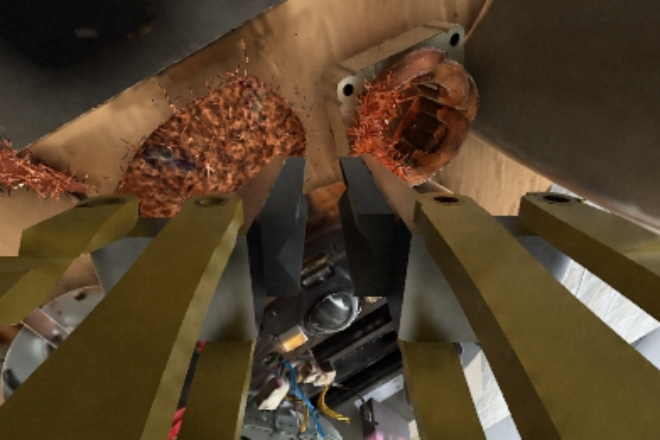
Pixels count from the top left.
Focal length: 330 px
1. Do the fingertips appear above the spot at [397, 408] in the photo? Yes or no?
yes
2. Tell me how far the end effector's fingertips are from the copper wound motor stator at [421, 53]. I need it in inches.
3.5in
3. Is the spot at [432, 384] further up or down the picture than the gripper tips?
down
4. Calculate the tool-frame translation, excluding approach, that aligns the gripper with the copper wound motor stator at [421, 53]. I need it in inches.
1.8in right, then 1.9in up
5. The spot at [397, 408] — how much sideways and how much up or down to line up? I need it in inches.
3.4in right, then 10.8in down
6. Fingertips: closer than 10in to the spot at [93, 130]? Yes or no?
yes
